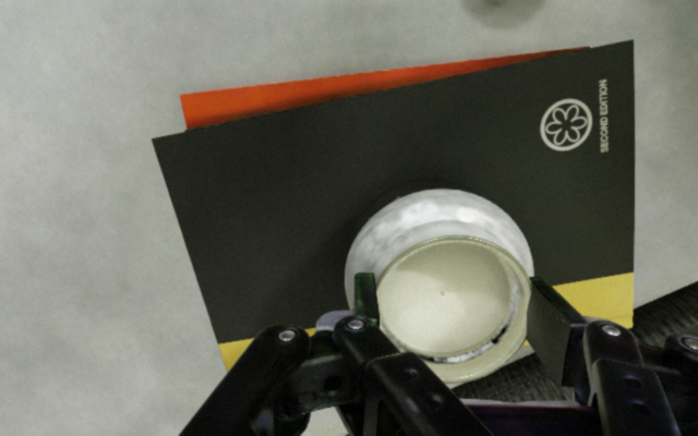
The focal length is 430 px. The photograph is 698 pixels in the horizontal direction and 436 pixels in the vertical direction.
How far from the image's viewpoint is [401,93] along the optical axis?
21.0 centimetres

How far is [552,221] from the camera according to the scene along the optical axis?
0.229m

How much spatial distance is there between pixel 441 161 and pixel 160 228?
22.1cm

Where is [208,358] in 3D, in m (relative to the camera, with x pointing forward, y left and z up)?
(0.358, 0.117, -0.117)

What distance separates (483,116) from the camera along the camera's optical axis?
0.698ft

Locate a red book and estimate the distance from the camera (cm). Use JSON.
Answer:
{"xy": [244, 97], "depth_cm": 25.6}

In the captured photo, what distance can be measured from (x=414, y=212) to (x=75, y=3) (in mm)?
274

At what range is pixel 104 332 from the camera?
0.352m

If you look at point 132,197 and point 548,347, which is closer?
point 548,347

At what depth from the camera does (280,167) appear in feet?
0.726

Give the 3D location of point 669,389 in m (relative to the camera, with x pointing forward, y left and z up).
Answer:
(0.112, -0.084, -0.045)

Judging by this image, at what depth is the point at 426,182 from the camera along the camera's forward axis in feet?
0.627

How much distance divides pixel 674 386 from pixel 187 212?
0.214 meters

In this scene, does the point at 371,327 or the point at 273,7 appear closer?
the point at 371,327

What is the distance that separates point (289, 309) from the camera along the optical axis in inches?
9.66

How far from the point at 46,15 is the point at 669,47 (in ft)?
1.357

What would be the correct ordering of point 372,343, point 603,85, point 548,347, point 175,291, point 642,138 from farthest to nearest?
point 175,291 → point 642,138 → point 603,85 → point 548,347 → point 372,343

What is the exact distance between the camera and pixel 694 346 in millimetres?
111
